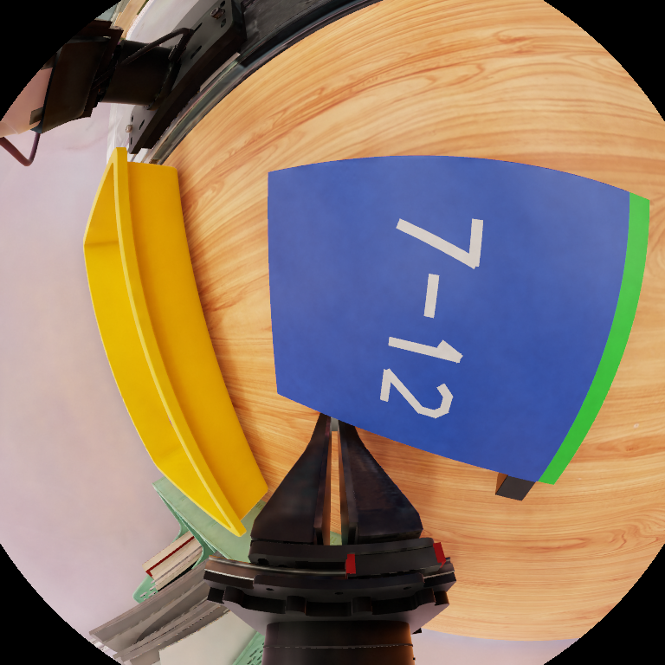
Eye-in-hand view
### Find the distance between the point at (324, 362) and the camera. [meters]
About 0.114 meters from the camera.

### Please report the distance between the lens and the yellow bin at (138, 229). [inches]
Its depth is about 6.4 inches.

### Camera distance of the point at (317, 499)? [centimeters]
Close to 8.5 centimeters.

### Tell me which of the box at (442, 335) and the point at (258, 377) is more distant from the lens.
the point at (258, 377)

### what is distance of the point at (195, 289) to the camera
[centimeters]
Approximately 21.2 centimeters.

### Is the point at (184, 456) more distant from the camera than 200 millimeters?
yes

